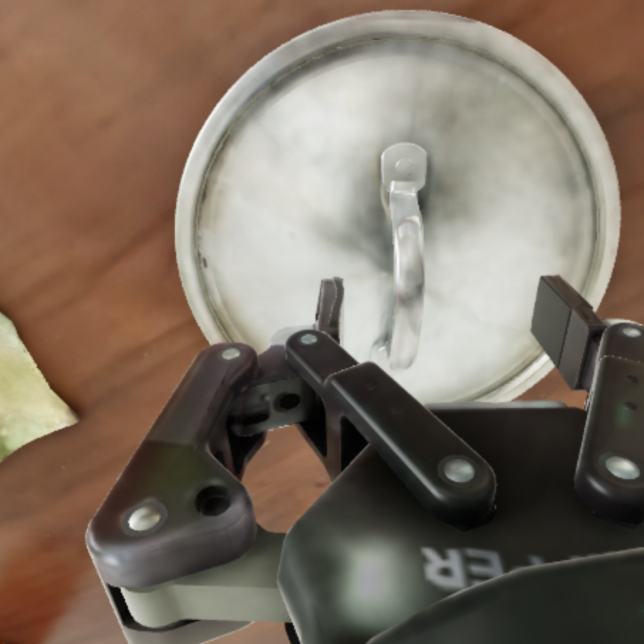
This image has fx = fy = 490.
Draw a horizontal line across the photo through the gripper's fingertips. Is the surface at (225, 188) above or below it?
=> The surface at (225, 188) appears above the gripper's fingertips in the photo.
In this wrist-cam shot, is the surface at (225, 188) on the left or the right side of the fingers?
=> Confirmed: left.
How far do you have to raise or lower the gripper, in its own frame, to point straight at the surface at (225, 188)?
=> Offset is 0.027 metres up.
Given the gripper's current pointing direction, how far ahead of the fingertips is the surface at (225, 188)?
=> Roughly 0.046 metres.
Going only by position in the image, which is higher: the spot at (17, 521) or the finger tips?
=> The finger tips are higher in the image.
